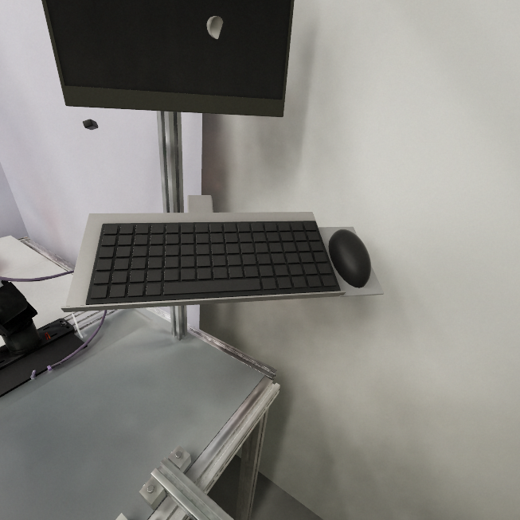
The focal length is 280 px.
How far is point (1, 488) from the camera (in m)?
0.431
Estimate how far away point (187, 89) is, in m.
0.377
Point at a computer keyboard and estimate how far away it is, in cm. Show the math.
Location: (223, 263)
Edge pixels: (94, 264), (326, 251)
Size in pixels = √((326 - 94)² + (264 - 251)²) = 232 px
True size ≈ 34.7 cm
Depth = focal length · true size / size in pixels = 280 · 34.7 / 232 = 41.9 cm
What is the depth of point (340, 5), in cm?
41.4
